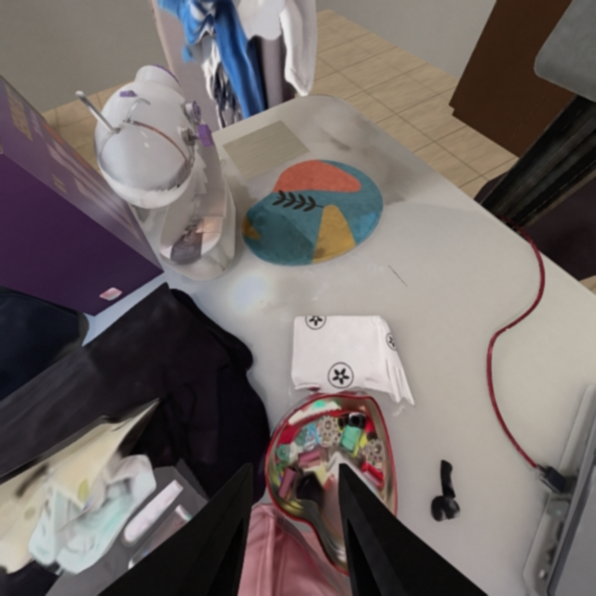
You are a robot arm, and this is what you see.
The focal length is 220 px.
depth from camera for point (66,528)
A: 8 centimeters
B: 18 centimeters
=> B
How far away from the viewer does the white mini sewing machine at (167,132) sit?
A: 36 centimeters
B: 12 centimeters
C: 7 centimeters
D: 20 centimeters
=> D
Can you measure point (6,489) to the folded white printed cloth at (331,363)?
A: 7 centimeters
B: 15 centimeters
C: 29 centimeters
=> C
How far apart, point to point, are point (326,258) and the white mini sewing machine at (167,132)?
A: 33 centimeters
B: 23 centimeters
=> B
